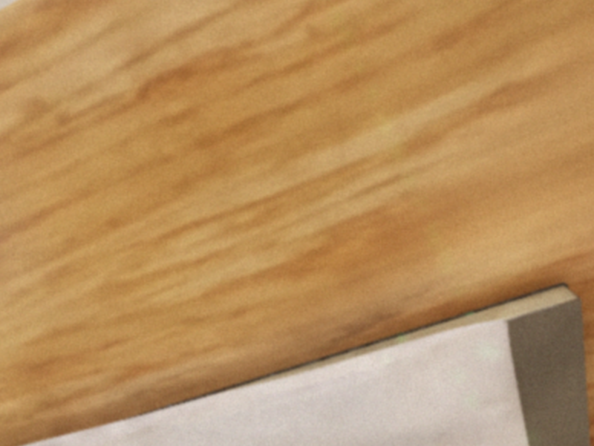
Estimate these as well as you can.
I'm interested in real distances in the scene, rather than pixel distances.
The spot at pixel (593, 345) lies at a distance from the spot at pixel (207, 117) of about 10 cm.
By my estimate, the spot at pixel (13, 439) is 11 cm from the camera.
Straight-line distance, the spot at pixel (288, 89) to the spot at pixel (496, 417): 9 cm.
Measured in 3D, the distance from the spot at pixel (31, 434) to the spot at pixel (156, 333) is 5 cm.
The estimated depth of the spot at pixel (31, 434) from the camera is 11 cm.
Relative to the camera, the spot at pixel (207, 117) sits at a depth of 9 cm.
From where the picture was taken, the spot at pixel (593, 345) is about 13 cm away.
